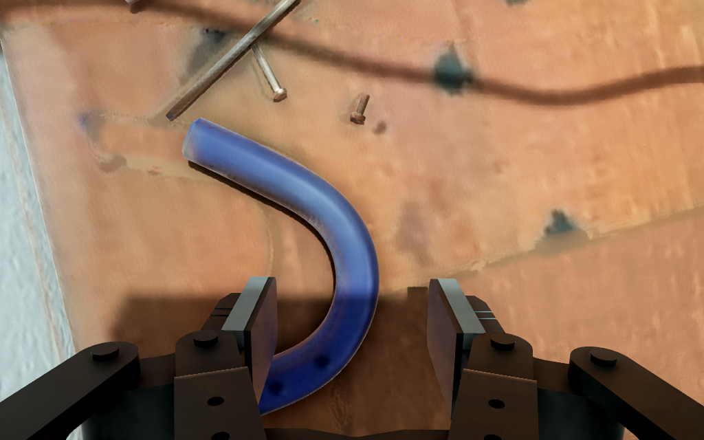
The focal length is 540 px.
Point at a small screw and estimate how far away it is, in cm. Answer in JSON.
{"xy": [258, 51], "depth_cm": 17.6}
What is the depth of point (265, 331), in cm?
13.8
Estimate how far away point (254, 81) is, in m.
0.180
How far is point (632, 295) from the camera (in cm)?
18.5
